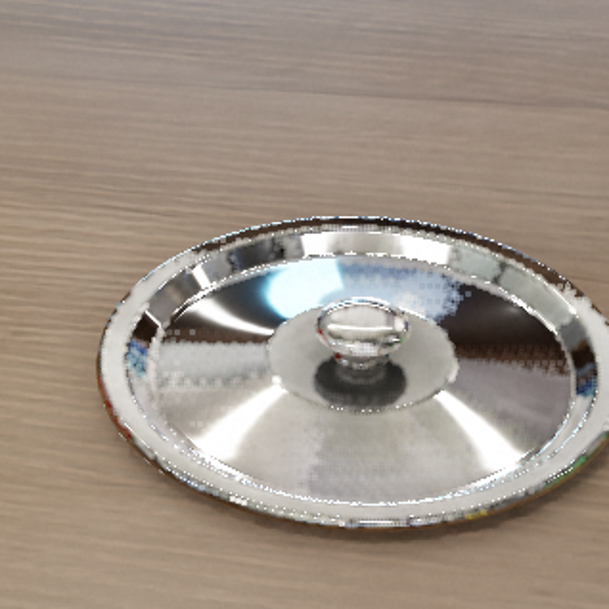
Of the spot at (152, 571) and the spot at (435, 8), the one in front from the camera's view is the spot at (152, 571).
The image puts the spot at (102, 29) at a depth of 64.9 centimetres.
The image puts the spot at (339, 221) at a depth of 57.7 centimetres.
